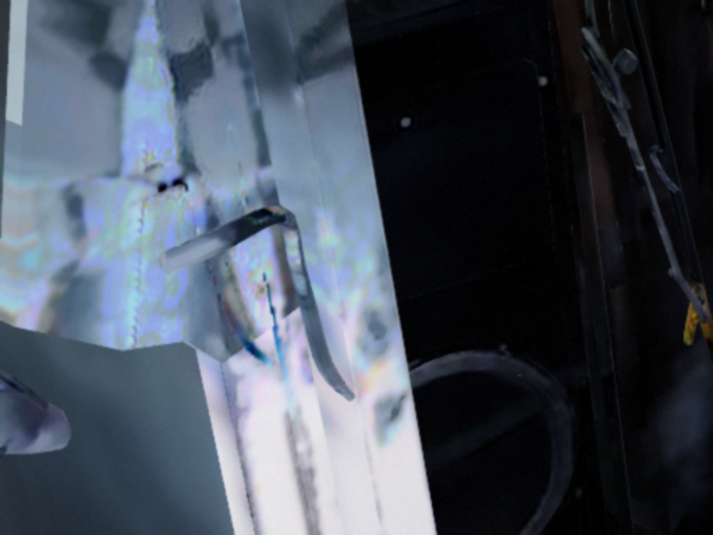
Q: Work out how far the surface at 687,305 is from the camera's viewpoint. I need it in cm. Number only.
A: 280
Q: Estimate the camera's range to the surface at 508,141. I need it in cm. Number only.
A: 203
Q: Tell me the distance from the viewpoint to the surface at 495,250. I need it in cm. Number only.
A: 208
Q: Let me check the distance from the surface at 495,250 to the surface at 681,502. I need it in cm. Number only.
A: 105
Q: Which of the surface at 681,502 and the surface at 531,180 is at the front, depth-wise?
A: surface at 531,180
